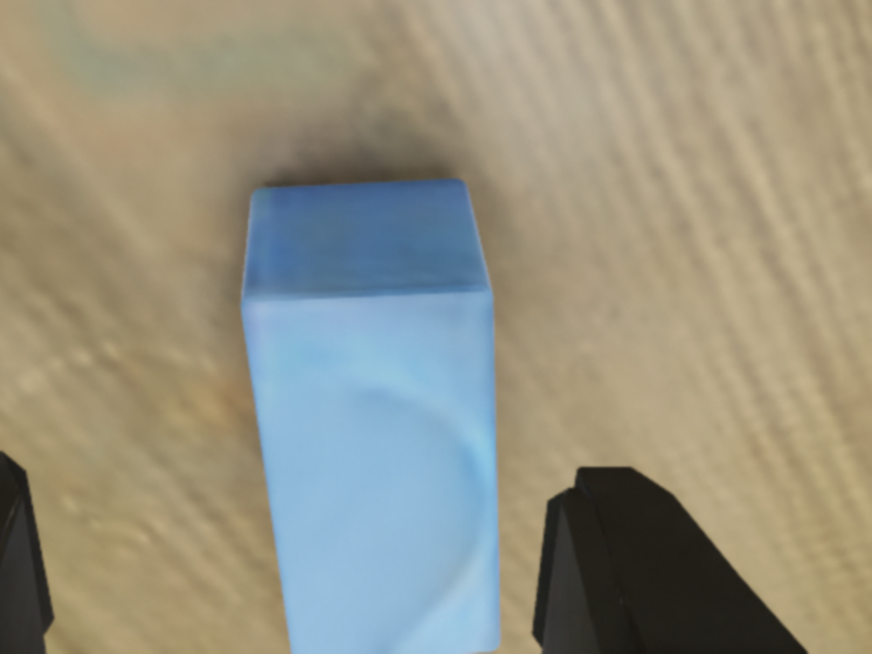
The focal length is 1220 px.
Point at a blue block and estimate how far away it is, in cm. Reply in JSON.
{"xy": [362, 453], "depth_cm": 14.9}
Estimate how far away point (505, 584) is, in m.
0.200
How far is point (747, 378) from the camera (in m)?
0.180
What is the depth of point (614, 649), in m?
0.095
